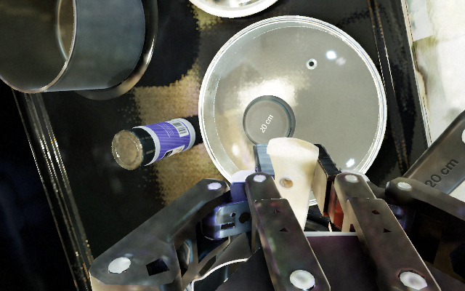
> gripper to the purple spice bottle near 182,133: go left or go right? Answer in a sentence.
I'm going with left.
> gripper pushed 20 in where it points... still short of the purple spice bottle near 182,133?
No
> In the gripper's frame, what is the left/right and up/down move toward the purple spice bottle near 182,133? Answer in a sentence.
Go 3.8 in to the left and 2.4 in down.
